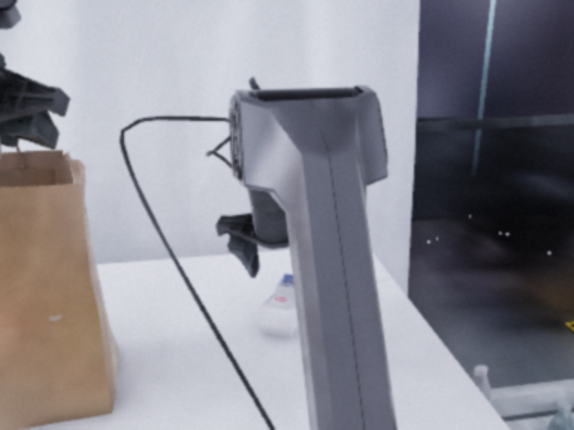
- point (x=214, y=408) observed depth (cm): 66
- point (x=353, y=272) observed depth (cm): 32
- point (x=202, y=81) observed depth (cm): 103
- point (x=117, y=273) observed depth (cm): 97
